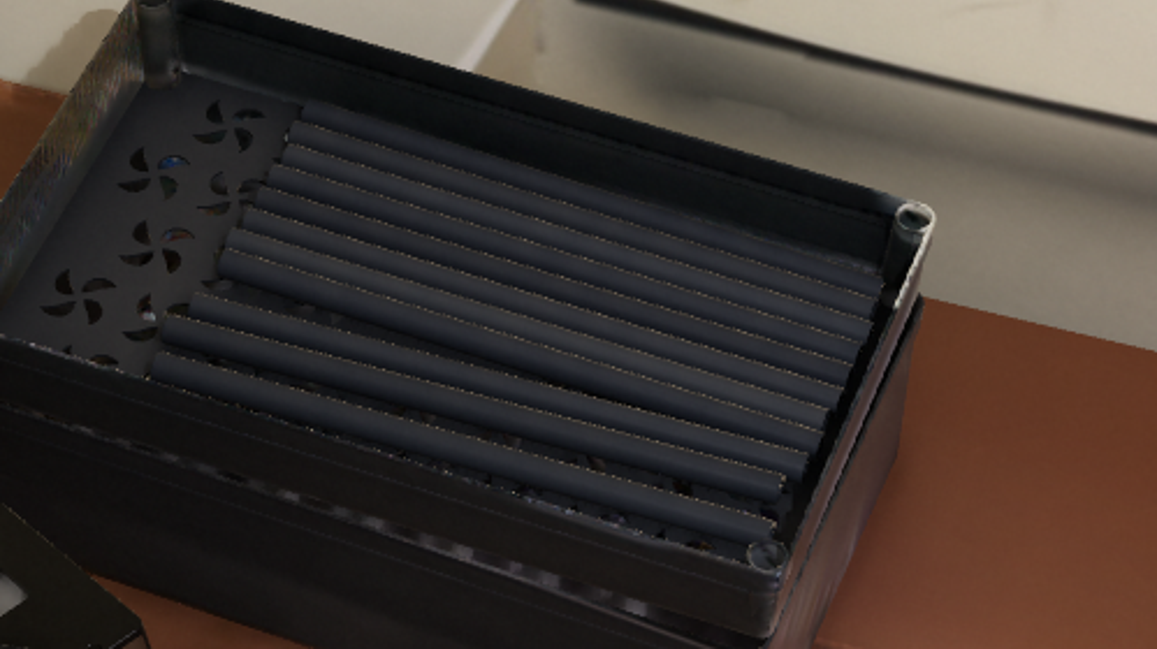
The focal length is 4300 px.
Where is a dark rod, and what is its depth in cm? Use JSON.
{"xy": [518, 351], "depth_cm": 170.9}
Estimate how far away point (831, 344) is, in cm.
171.9
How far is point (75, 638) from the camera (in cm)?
140.2
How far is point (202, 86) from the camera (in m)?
1.815
